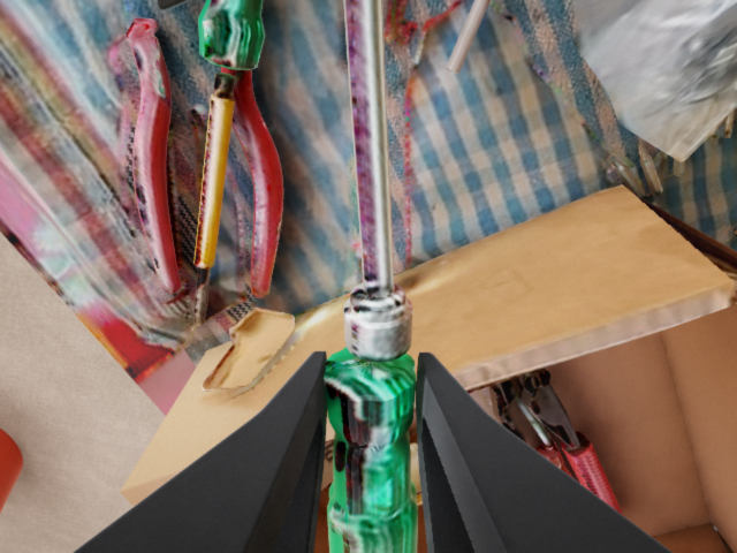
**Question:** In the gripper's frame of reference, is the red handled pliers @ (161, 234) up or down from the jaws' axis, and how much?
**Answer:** 1.4 cm down

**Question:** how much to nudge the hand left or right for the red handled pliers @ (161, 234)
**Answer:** 9.0 cm to the left

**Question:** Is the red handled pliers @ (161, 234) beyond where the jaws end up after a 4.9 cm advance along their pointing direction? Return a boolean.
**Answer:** True

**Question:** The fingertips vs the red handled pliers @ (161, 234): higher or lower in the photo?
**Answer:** Lower

